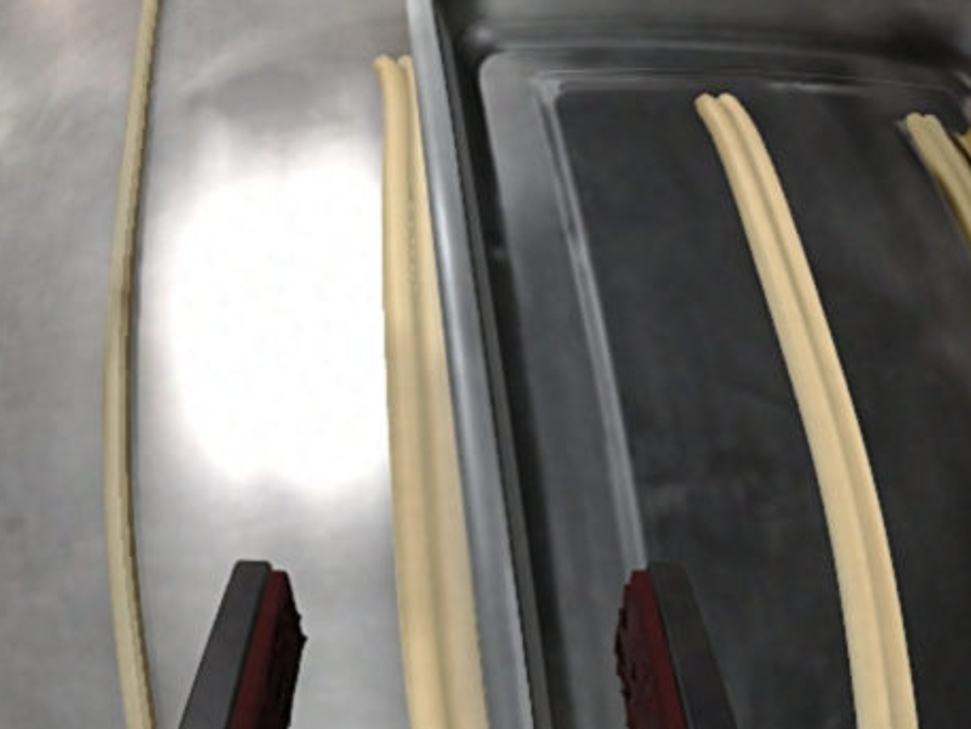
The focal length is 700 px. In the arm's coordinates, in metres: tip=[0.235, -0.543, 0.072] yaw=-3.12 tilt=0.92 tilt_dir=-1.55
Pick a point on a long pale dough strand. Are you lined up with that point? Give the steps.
Long pale dough strand: pixel (134, 687)
Going straight down, the gripper lands at: (462, 621)
Error right in the picture ~ -0.106 m
Error up in the picture ~ -0.027 m
Picture right, in the arm's axes = (cos(yaw), sin(yaw)) = (cos(-3.12), sin(-3.12)) = (-1.000, -0.022)
Picture up, in the arm's axes = (-sin(yaw), cos(yaw)) = (0.022, -1.000)
Move = error right * picture right + error up * picture up = -0.106 * (-1.000, -0.022) + (-0.027) * (0.022, -1.000) = (0.105, 0.029) m
Target = tip + move = (0.235, -0.543) + (0.105, 0.029) = (0.340, -0.514) m
Length of the move = sqrt(0.105**2 + 0.029**2) = 0.109 m
Lined up (within 0.02 m)? 0.109 >= 0.02, so no
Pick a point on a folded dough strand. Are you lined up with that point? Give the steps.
Folded dough strand: pixel (757, 196)
Going straight down, the gripper lands at: (462, 621)
Error right in the picture ~ 0.116 m
Error up in the picture ~ 0.155 m
Picture right, in the arm's axes = (cos(yaw), sin(yaw)) = (cos(-3.12), sin(-3.12)) = (-1.000, -0.022)
Picture up, in the arm's axes = (-sin(yaw), cos(yaw)) = (0.022, -1.000)
Move = error right * picture right + error up * picture up = 0.116 * (-1.000, -0.022) + 0.155 * (0.022, -1.000) = (-0.113, -0.158) m
Target = tip + move = (0.235, -0.543) + (-0.113, -0.158) = (0.122, -0.701) m
Length of the move = sqrt((-0.113)**2 + (-0.158)**2) = 0.194 m
Lined up (within 0.02 m)? 0.194 >= 0.02, so no
